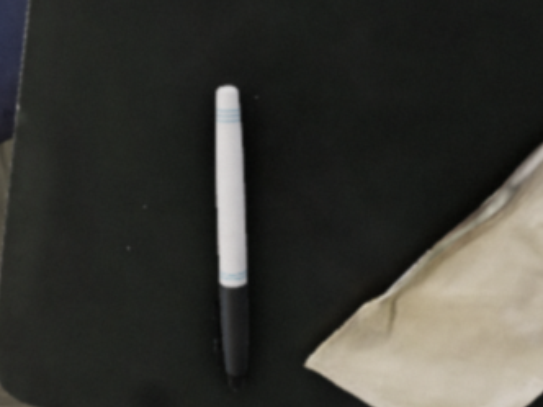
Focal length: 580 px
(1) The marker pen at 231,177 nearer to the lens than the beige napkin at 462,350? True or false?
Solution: true
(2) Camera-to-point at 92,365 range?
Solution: 0.277 metres
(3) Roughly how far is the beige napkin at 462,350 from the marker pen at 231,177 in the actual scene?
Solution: 0.140 metres
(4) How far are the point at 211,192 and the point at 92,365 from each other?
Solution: 0.106 metres
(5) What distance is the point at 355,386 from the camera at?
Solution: 0.277 metres
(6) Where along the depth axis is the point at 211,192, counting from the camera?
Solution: 0.254 metres
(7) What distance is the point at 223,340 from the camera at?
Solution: 0.265 metres
